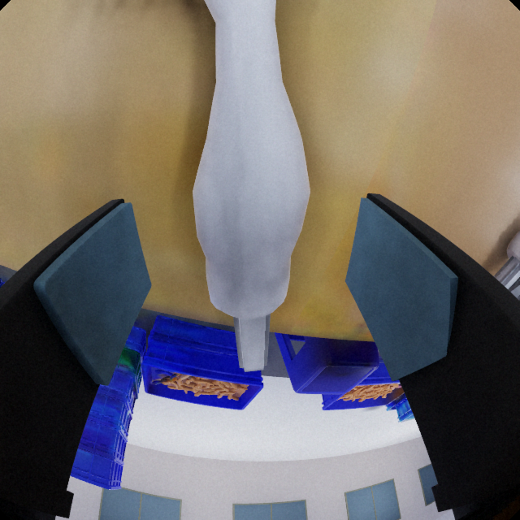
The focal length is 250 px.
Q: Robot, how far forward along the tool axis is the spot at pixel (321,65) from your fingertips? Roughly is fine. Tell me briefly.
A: 0.04 meters.
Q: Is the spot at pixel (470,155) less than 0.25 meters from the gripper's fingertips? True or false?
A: true
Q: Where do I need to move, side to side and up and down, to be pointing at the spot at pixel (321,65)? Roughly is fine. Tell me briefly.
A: It needs 0.03 meters to the right and 0.06 meters up.
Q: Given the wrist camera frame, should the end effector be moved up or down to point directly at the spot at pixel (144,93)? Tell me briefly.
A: Go up to aim at the spot at pixel (144,93).
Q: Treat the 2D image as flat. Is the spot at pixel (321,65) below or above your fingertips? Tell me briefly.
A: The spot at pixel (321,65) appears above the fingertips in the 2D image.
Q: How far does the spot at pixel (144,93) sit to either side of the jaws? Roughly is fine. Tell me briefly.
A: Maybe 0.04 meters to the left.
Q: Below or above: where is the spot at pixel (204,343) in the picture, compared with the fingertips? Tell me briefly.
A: The spot at pixel (204,343) appears below the fingertips in the picture.
